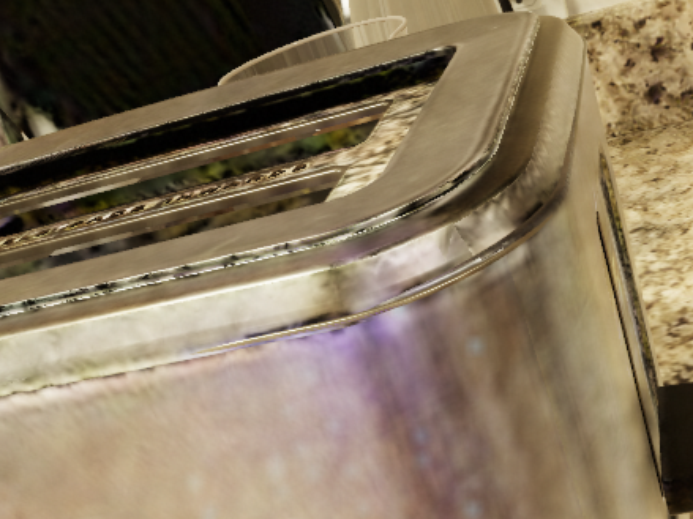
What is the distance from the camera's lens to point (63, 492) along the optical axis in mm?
181

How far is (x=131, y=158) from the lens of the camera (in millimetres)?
321

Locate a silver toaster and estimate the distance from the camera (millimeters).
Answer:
[188, 390], 162 millimeters

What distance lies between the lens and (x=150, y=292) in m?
0.164

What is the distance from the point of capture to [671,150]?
683 millimetres

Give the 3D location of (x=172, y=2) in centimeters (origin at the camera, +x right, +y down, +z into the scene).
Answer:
(-11.6, -17.5, 68.8)

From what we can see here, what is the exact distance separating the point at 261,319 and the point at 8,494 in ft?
0.233

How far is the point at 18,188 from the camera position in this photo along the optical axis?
1.110ft

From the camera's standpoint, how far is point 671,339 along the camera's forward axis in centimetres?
44.8

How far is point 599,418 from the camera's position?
170mm

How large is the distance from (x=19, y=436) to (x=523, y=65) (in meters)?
0.135

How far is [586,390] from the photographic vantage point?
0.545 feet

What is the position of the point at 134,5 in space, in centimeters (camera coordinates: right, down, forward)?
(-14.3, -17.4, 69.5)
